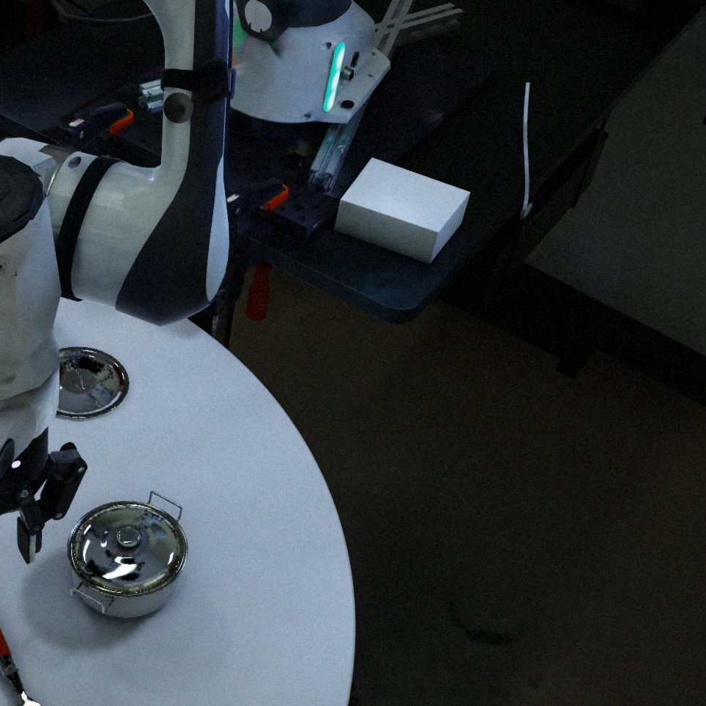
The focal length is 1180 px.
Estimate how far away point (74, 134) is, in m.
1.213
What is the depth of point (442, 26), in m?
1.531
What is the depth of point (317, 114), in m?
1.258
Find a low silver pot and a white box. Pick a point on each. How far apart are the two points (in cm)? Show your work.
Low silver pot: at (115, 609), depth: about 96.0 cm
White box: at (409, 203), depth: about 118.9 cm
Gap across the image: about 44.8 cm
Depth gap = 118.9 - 96.0 = 22.9 cm
Straight-line distance = sqrt(gap across the image^2 + depth gap^2) = sqrt(44.8^2 + 22.9^2) = 50.3 cm
